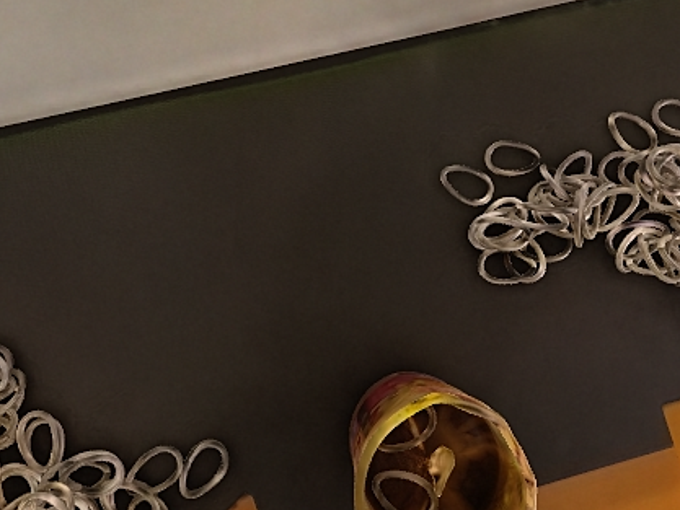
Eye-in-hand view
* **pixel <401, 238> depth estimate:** 243 millimeters.
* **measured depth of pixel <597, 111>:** 252 millimeters.
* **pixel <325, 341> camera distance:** 236 millimeters.
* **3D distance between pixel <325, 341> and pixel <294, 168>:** 96 millimeters.
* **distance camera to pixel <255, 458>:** 228 millimeters.
